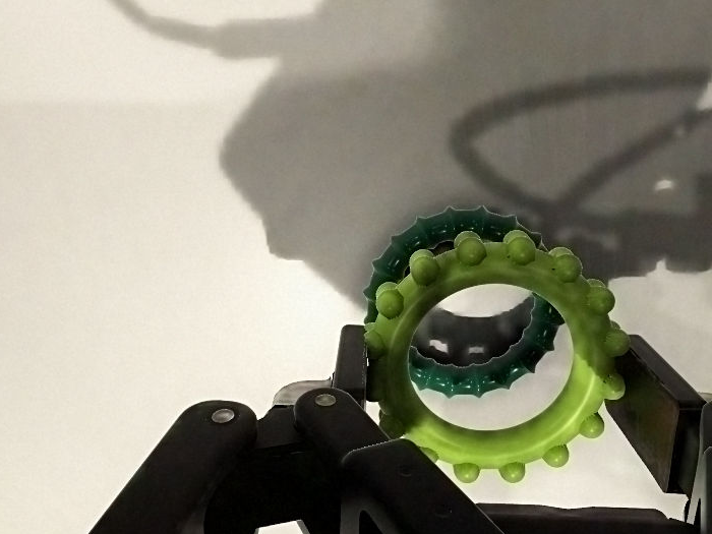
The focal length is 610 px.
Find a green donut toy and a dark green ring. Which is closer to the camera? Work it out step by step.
Green donut toy: pixel (523, 258), depth: about 14.2 cm
Dark green ring: pixel (539, 341), depth: about 18.8 cm
Depths: 14.2 < 18.8
Closer to the camera: green donut toy
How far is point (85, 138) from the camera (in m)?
0.186
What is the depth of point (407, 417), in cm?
15.5
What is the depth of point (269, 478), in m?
0.109
